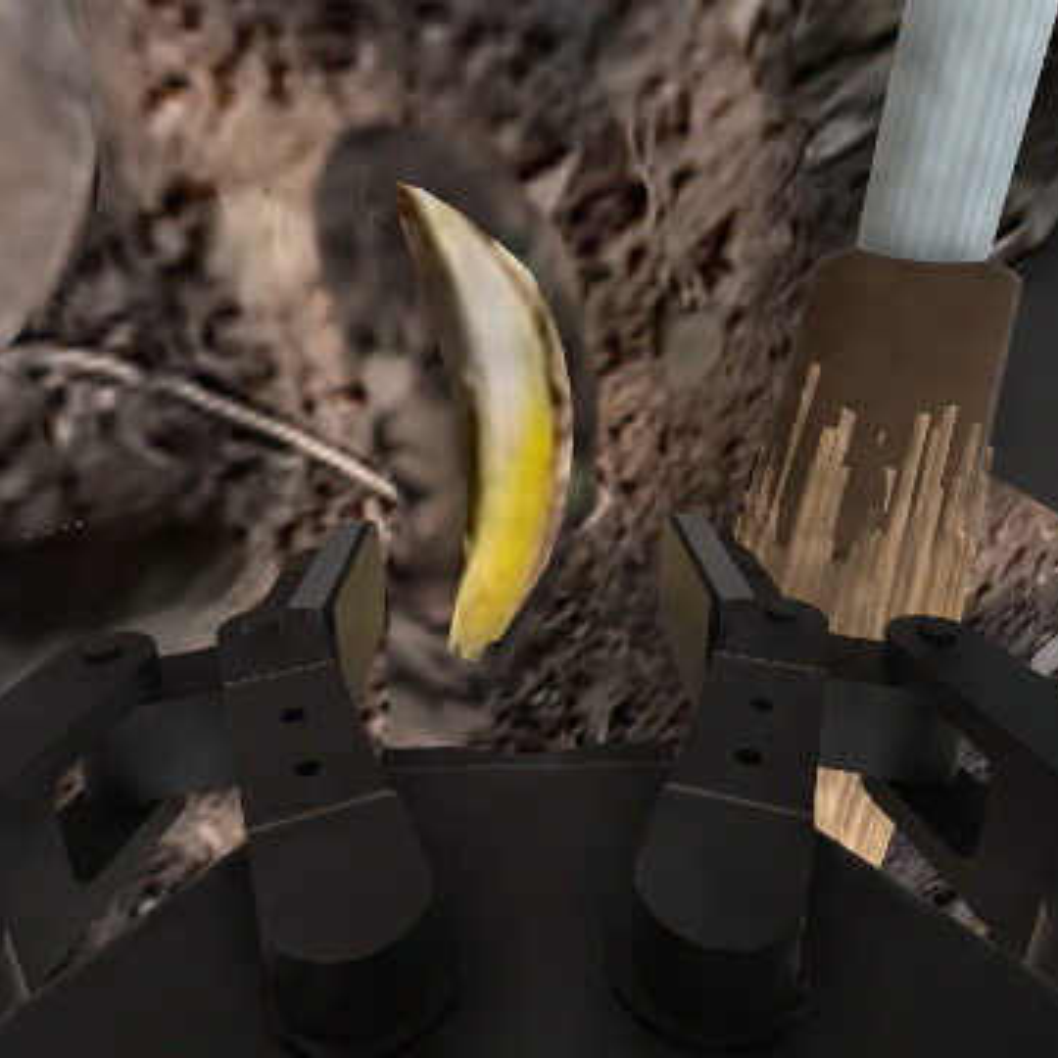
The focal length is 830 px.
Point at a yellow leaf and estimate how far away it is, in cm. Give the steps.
Position in the image: (524, 404)
Edges: (475, 223), (518, 610)
Size in the image = sqrt((518 - 475)^2 + (610 - 223)^2) = 389 px
True size ≈ 9.6 cm
Depth = focal length * true size / size in the image = 830 * 9.6 / 389 = 20.5 cm
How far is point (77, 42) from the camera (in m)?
0.118
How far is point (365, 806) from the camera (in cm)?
6.7
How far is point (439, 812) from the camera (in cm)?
7.8
